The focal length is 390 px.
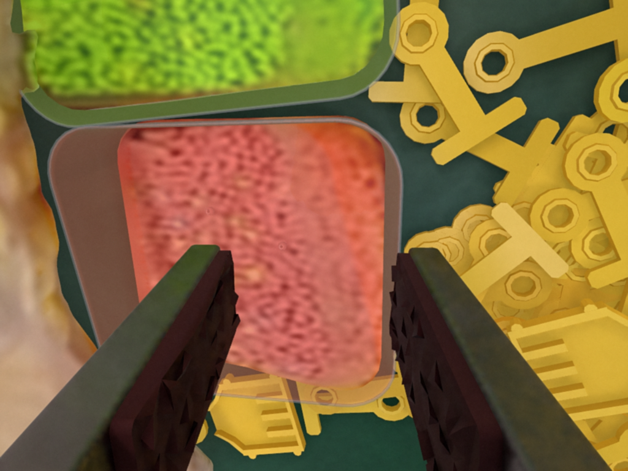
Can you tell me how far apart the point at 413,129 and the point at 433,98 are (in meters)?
0.01

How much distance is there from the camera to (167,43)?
14.3 centimetres

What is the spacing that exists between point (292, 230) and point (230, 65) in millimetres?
66

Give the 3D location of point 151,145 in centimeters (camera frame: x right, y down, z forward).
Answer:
(-6.9, -3.8, 16.6)

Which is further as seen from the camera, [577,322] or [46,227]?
[46,227]

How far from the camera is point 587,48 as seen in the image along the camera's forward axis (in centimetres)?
13.1

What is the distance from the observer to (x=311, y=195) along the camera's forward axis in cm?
15.8

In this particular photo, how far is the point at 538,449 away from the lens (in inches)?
1.22

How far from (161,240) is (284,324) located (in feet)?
0.22

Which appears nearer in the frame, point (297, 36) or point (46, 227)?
point (297, 36)

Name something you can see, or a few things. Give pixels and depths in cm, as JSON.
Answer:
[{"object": "yellow t-shaped link", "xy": [541, 139], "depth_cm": 14.2}]

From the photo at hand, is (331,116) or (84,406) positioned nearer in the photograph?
(84,406)

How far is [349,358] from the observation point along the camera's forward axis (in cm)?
16.0

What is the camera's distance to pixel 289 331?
0.16 meters

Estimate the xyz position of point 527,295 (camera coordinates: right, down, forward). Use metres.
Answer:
(0.083, 0.023, 0.154)

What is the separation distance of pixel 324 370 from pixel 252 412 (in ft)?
0.20

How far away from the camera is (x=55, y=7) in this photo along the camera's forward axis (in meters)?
0.14

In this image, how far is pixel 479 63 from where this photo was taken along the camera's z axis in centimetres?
13.9
